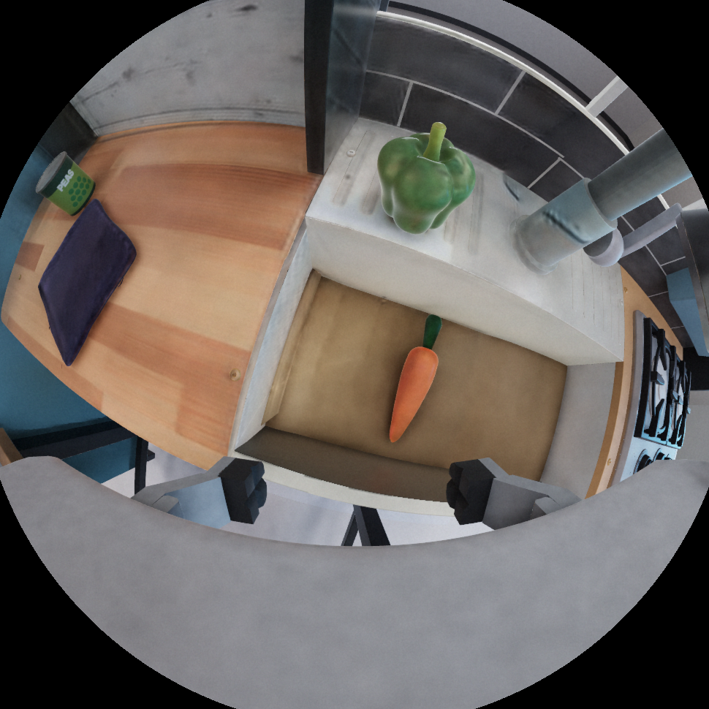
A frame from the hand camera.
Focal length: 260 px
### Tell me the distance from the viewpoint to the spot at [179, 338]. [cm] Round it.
About 13 cm from the camera.

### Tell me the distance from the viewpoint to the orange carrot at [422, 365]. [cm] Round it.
About 21 cm from the camera.

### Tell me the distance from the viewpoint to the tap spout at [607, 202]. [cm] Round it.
About 8 cm from the camera.

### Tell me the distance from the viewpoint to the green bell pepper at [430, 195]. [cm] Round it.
About 10 cm from the camera.

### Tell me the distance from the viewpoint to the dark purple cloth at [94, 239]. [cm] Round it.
About 11 cm from the camera.

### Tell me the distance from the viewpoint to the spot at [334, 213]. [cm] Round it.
About 14 cm from the camera.

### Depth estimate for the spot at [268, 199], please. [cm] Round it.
Depth: 14 cm.

